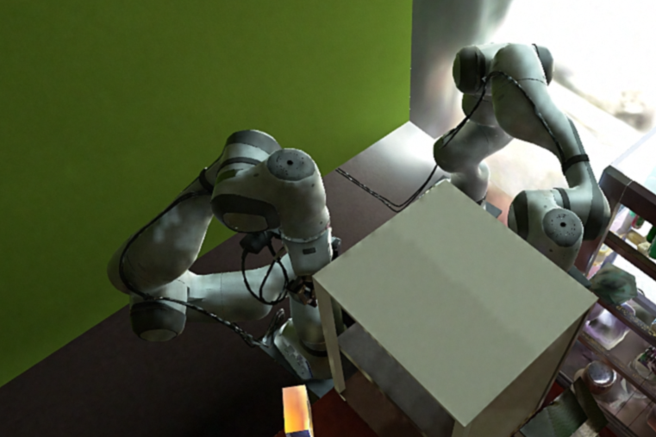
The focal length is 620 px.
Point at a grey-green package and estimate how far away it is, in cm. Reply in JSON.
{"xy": [616, 290], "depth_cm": 168.9}
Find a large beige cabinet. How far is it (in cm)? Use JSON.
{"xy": [421, 308], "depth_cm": 87.8}
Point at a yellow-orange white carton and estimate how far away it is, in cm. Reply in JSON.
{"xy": [296, 402], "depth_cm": 115.9}
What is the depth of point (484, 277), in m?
0.908
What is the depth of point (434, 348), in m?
0.842
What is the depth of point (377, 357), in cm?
107.5
